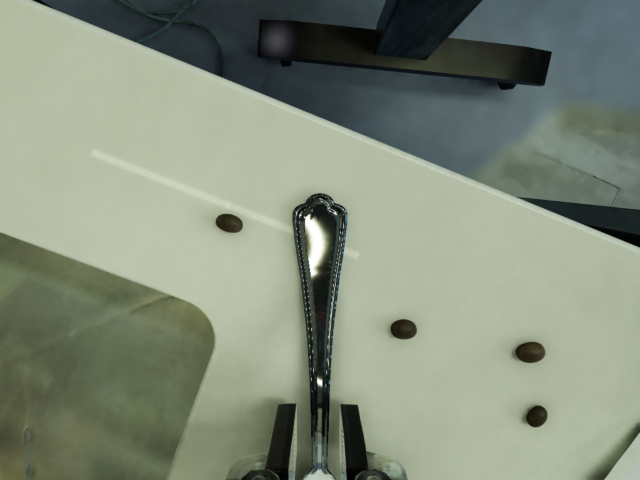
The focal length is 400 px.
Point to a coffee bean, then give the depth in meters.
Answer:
[530, 350], 0.157 meters

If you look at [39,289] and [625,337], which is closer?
[625,337]

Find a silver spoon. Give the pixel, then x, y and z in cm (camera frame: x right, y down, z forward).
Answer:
[315, 240], at (-0.2, 0.0, 15.2)

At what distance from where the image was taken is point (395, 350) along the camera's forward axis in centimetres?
16.2

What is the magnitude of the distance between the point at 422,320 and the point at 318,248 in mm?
51

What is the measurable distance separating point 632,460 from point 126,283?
334 mm

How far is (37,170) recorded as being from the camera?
150 millimetres

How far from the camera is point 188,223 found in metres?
0.153

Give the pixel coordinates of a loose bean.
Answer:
(222, 222)

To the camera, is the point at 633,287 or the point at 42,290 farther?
the point at 42,290

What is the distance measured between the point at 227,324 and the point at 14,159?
0.100 meters

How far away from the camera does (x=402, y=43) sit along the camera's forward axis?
748mm

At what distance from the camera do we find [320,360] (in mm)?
154

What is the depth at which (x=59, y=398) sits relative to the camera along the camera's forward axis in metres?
0.346

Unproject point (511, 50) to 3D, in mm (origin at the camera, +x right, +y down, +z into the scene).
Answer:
(400, -396, 836)

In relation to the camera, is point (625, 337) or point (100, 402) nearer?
point (625, 337)

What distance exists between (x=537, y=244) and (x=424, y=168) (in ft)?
0.176

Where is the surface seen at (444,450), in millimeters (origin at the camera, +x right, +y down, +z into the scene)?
(53, 89, 169)

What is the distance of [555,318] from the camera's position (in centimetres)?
16.0

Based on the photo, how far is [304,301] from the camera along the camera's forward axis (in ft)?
0.508
